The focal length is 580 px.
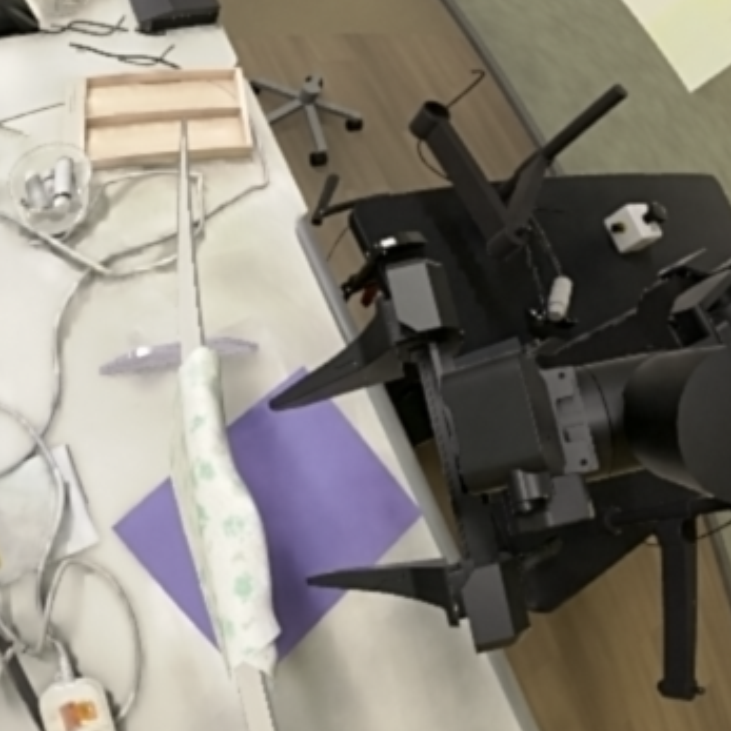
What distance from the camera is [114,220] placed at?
76.3 centimetres

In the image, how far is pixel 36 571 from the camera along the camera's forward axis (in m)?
0.578

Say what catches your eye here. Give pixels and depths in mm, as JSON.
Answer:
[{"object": "cloth", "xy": [192, 447], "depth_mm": 313}, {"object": "clear cup", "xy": [49, 222], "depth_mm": 690}]

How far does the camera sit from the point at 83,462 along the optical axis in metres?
0.643

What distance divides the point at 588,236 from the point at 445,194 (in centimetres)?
31.8

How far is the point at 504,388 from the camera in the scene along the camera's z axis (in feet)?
0.663

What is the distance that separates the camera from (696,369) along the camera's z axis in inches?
6.86

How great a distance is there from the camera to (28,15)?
80.1cm

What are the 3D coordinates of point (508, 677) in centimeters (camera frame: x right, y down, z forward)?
(20.6, 44.6, 73.8)

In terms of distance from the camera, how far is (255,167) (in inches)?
34.39

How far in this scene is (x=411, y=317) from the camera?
26.8cm

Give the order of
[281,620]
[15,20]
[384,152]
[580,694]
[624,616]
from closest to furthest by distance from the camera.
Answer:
[281,620], [15,20], [580,694], [624,616], [384,152]

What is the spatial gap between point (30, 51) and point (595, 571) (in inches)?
50.91

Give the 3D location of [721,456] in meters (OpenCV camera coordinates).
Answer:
(0.121, 0.025, 0.172)

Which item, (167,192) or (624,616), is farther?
(624,616)

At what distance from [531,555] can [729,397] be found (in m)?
0.634

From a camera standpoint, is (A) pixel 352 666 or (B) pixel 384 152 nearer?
(A) pixel 352 666

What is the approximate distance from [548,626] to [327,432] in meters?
1.225
